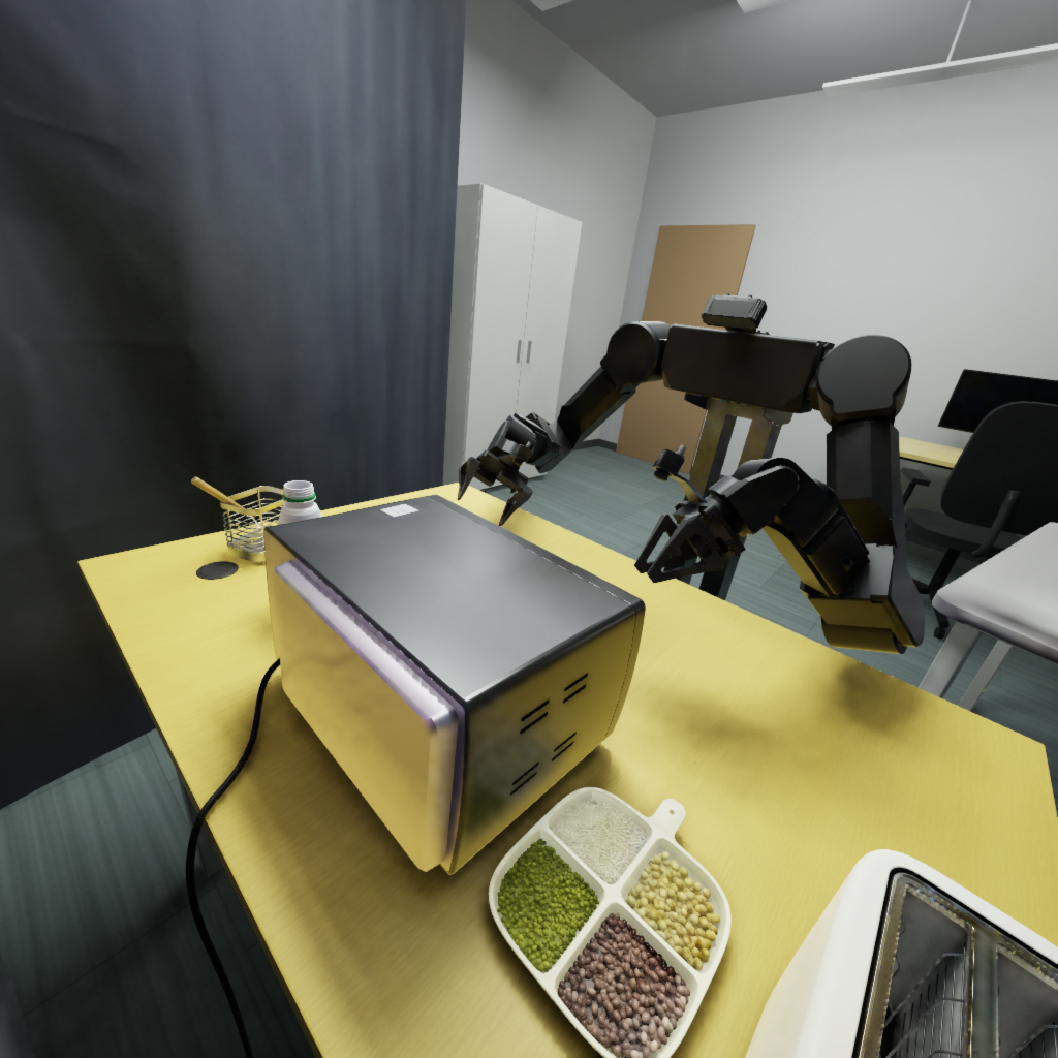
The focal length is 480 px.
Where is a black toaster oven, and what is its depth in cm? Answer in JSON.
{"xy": [531, 674], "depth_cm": 35.7}
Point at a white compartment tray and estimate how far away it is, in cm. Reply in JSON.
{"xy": [610, 895], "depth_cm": 38.6}
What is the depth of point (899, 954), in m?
0.296
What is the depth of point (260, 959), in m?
0.924
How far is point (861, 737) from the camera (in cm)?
61.0
